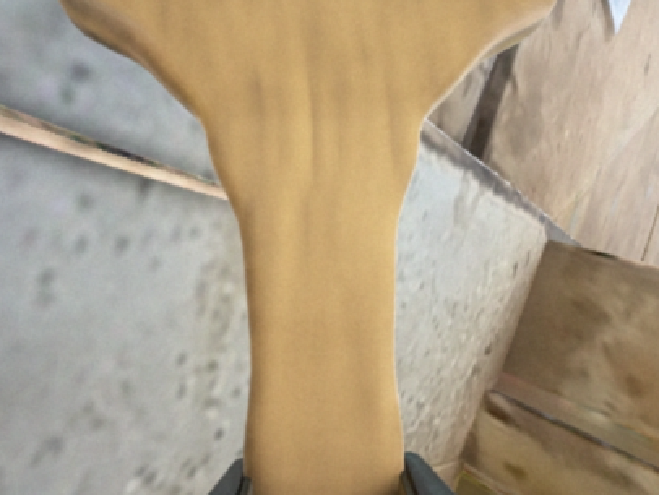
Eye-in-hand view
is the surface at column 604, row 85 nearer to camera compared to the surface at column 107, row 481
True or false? False
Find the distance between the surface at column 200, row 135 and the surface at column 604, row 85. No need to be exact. Somewhere around 19in.
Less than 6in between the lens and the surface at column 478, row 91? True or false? False
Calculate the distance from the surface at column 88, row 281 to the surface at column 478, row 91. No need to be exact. I get 11in.
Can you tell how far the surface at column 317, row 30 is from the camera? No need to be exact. The surface at column 317, row 30 sits about 4in away.
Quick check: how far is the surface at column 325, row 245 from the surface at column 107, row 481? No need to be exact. It comes to 6in.
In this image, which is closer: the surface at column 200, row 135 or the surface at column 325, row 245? That's the surface at column 325, row 245.
